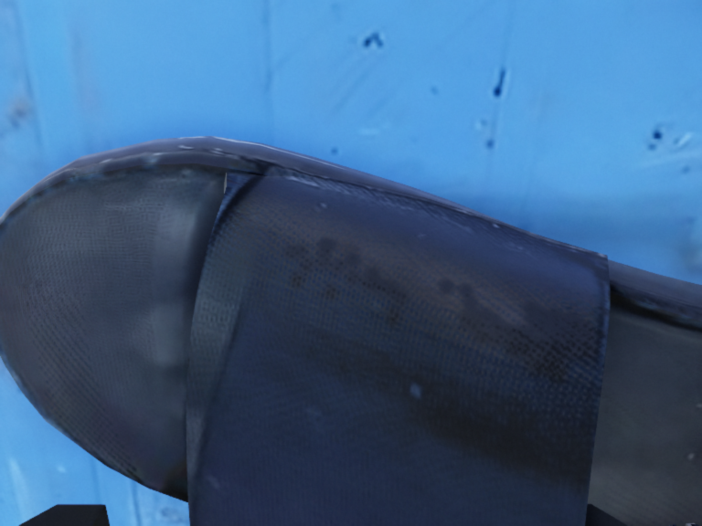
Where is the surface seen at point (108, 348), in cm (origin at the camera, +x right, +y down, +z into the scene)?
(-6.2, 2.2, 16.8)

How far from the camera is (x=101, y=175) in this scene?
0.144 m

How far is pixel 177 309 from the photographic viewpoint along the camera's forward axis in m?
0.164

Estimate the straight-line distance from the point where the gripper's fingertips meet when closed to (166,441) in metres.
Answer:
0.058

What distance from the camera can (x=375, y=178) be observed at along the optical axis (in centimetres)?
16.0

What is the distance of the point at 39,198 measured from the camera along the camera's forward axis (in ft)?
0.480

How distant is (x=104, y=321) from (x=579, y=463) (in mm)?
116

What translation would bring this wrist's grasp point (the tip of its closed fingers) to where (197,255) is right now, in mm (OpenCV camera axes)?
(-32, -42, 13)

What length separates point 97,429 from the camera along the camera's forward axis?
0.175 m

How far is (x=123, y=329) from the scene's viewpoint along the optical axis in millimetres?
166

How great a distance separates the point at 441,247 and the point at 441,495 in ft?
0.156

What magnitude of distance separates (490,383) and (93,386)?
10.9 cm

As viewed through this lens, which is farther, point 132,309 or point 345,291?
point 132,309

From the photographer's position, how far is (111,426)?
176 millimetres

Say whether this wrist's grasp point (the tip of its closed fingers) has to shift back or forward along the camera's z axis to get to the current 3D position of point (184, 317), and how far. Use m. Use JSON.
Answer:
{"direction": "forward", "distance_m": 0.021}

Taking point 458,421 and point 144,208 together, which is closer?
point 458,421

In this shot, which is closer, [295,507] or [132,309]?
[295,507]

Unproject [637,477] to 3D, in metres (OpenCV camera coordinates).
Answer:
(0.079, 0.059, 0.181)

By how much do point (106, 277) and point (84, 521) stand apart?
0.061 m

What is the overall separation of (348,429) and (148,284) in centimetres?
6.9

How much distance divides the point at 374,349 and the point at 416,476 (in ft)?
0.078

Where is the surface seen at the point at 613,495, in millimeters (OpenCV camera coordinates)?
(74, 65, 184)

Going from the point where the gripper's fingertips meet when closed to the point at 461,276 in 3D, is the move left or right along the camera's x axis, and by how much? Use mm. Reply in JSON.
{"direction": "right", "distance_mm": 26}

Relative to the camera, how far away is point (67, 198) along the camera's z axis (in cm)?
14.7

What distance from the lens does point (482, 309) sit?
12.1 cm
